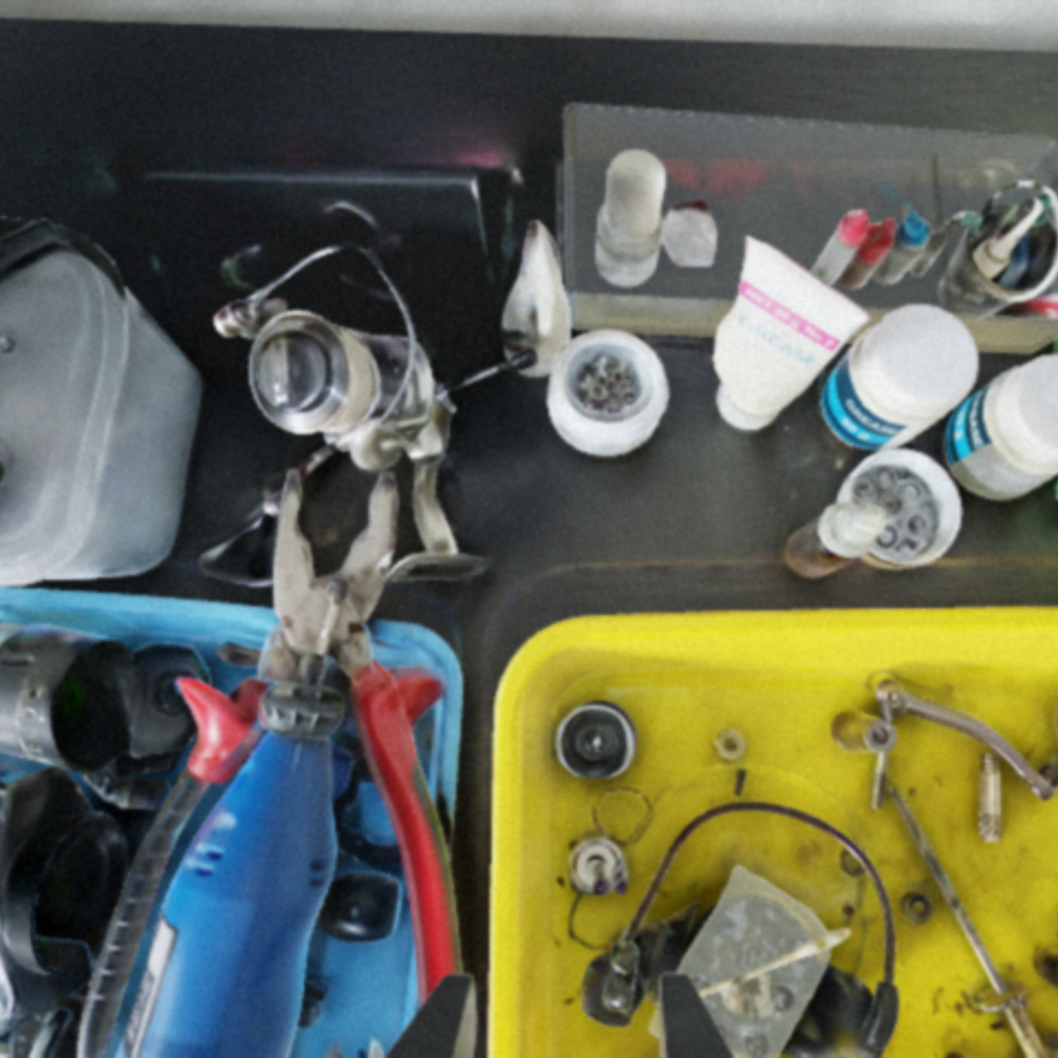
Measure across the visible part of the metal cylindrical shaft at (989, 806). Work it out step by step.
Real size ≈ 3.3 cm
Edge pixels: (989, 753), (989, 841)
Size in the image = 841 − 753 = 88 px
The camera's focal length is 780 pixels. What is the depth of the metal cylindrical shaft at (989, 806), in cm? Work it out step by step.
Distance = focal length × real size ÷ size in the image = 780 × 3.3 ÷ 88 = 29.2 cm
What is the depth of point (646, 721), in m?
0.314
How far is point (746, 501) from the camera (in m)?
0.338
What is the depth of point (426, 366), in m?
0.288
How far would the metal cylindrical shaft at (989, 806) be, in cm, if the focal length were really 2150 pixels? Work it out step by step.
Distance = focal length × real size ÷ size in the image = 2150 × 3.3 ÷ 88 = 80.6 cm
